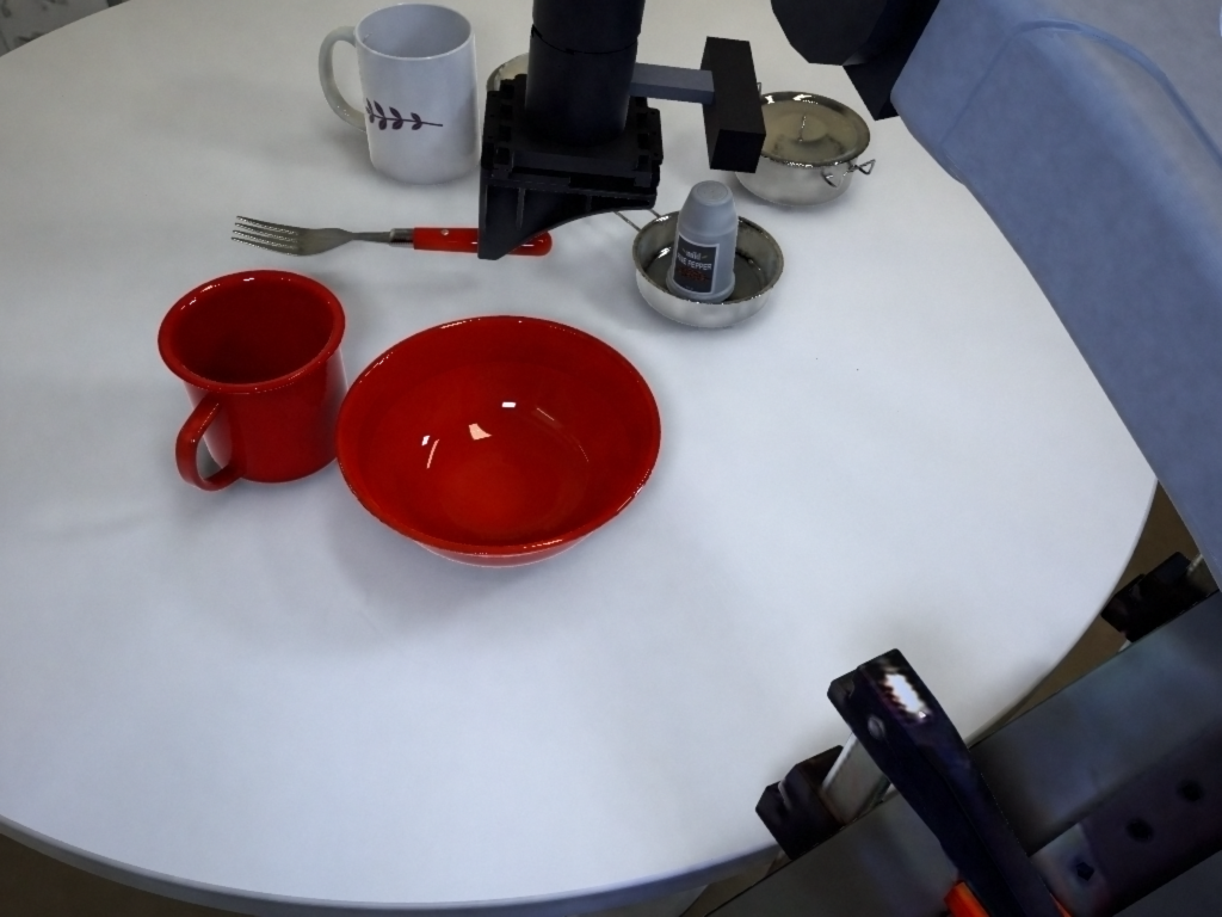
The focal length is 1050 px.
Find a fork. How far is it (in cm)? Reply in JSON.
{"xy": [456, 241], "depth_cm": 65.0}
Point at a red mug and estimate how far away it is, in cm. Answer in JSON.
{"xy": [216, 338], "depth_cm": 57.1}
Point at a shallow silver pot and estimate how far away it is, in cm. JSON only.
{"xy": [770, 180], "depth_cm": 74.9}
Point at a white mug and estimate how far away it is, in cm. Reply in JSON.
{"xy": [397, 94], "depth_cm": 70.6}
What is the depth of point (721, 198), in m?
0.639
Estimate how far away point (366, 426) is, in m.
0.547
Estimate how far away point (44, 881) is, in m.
1.135
